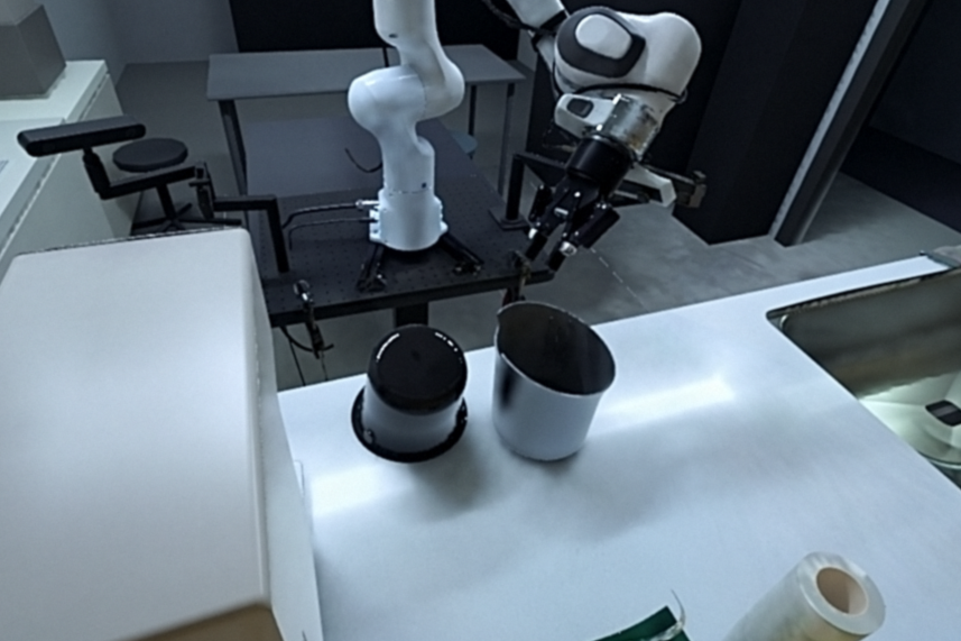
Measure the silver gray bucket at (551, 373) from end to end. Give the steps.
Physical span ≈ 21.2 cm
Opposite edges: (549, 460), (557, 307)
Span in the image = √((557 - 549)² + (460 - 307)²) = 153 px
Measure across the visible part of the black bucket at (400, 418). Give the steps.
Physical span ≈ 19.0 cm
Opposite edges: (409, 325), (409, 463)
Span in the image = 463 - 325 = 138 px
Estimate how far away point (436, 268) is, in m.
1.23
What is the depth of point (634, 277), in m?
2.55
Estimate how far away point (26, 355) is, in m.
0.34
